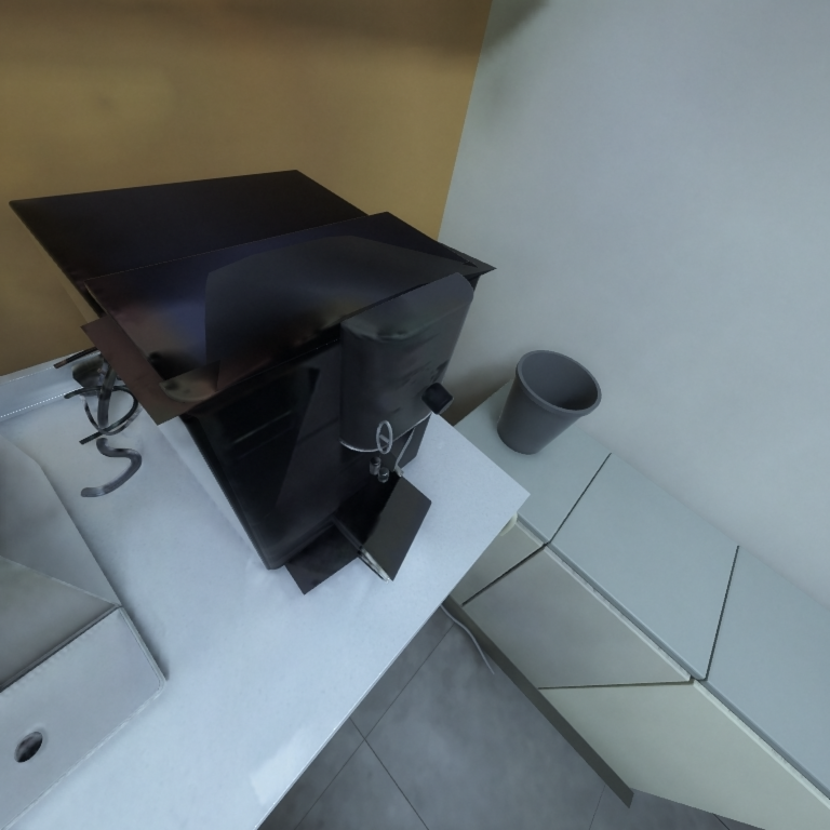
Input: Tell me if the grey bin at [529, 418] would slide into a 14 cm opening without touching the sides. (yes/no)
Output: No
Input: Quick one: the grey bin at [529, 418] or the black coffee machine at [340, 390], which is farther out from the camera?
Output: The grey bin
Input: From where this photo was taken, how far away is the drip tray at [79, 685] in centimeters?
Output: 32.3 cm
